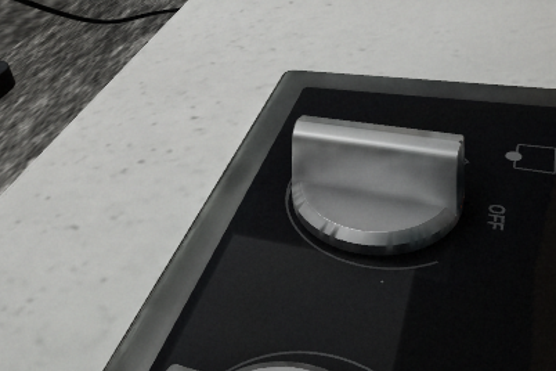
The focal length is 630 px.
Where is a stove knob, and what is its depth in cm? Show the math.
Position in the image: (414, 179)
Endpoints: (292, 179), (463, 200)
Span in pixels = sqrt((463 - 292)**2 + (200 - 179)**2) = 172 px
Real span ~ 4.1 cm
Distance from the camera = focal length * real span / span in pixels = 630 * 4.1 / 172 = 15.0 cm
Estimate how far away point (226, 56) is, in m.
0.24
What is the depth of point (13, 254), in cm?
17.4
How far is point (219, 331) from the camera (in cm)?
13.6
